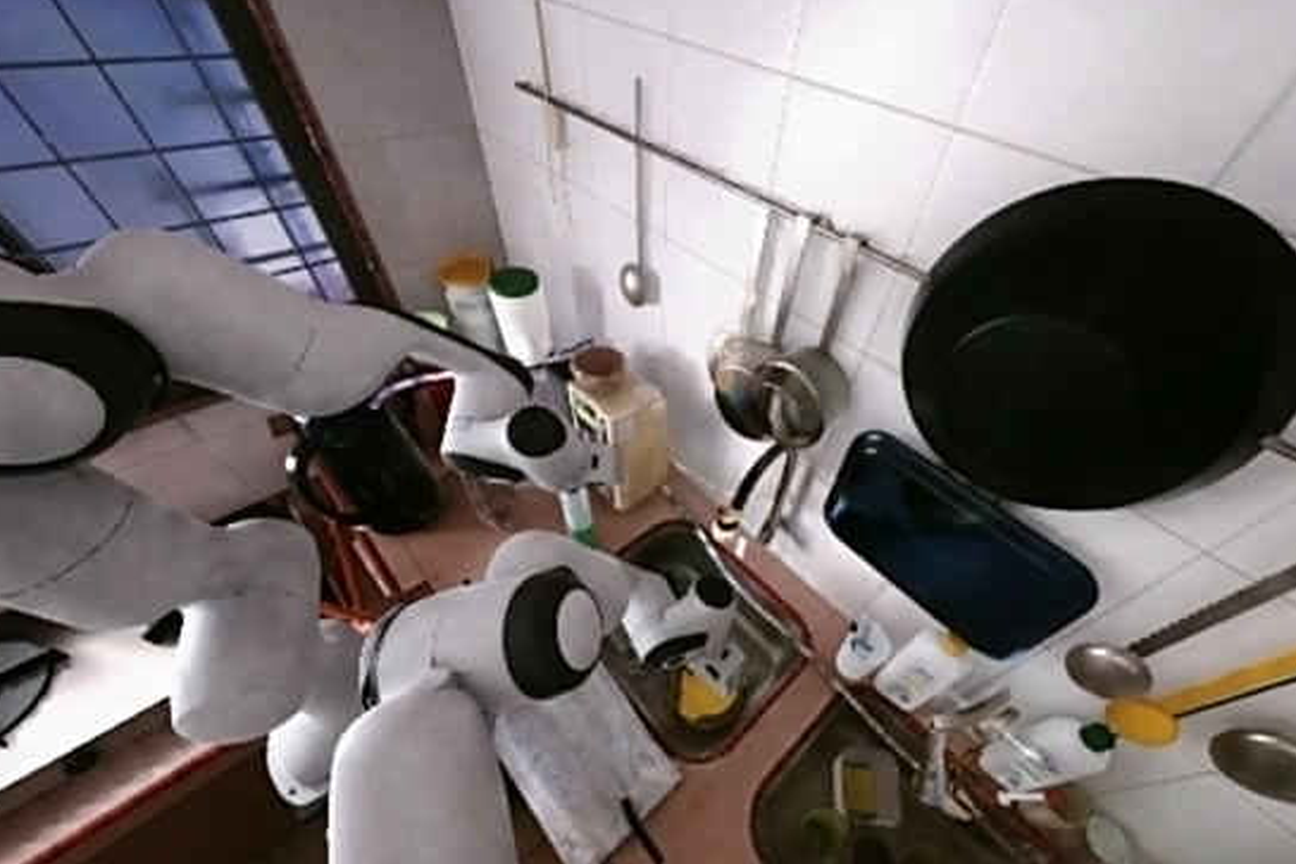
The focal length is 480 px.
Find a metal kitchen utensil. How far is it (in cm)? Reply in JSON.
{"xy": [794, 379], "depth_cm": 64.5}
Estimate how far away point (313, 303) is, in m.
0.43
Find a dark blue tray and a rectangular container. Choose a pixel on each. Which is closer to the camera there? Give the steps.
Dark blue tray: at (954, 577), depth: about 65.7 cm
Rectangular container: at (882, 758), depth: about 89.9 cm
Compare the depths: 65.7 < 89.9
Answer: dark blue tray
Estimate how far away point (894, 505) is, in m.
0.67
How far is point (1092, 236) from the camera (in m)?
0.38
